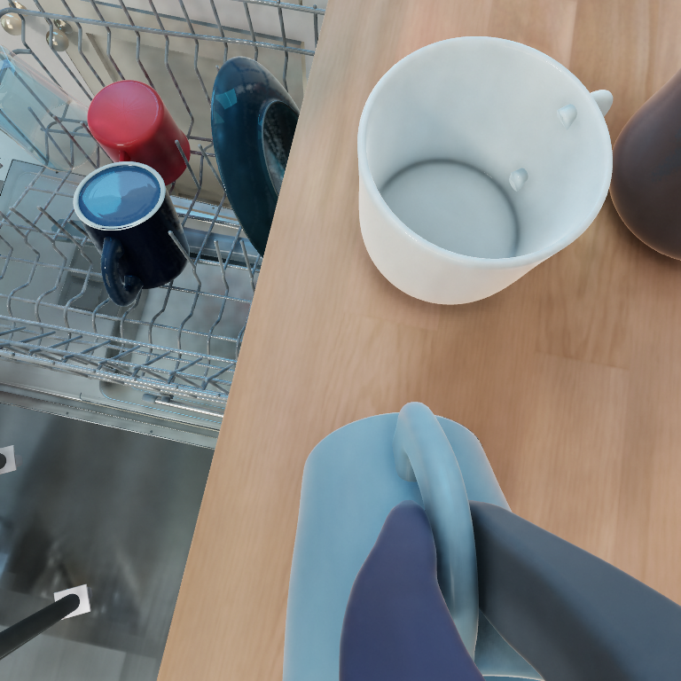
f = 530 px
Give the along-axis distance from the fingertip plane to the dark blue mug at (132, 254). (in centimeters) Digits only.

36.9

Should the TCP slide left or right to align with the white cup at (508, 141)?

right

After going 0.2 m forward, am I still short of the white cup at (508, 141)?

no

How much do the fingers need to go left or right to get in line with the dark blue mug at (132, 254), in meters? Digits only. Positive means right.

-0.202

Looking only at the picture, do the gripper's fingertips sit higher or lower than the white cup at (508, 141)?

lower

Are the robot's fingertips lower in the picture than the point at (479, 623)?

no

